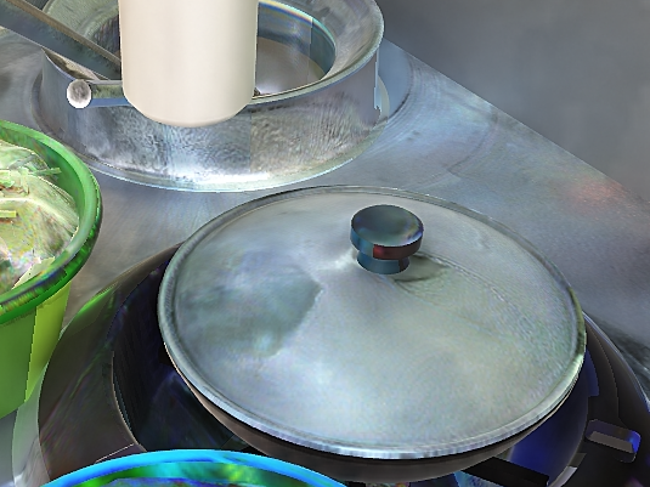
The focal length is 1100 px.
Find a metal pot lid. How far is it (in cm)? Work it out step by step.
Pixel: (356, 372)
Endpoints: (158, 307), (585, 336)
Size in the image = √((585 - 158)² + (336 - 307)²) = 428 px
Physical size ≈ 24.6 cm
Depth = focal length × physical size / size in the image = 1100 × 24.6 / 428 = 63.2 cm
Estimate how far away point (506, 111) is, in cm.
103.7
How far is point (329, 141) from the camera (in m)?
0.951
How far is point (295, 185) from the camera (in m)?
0.933
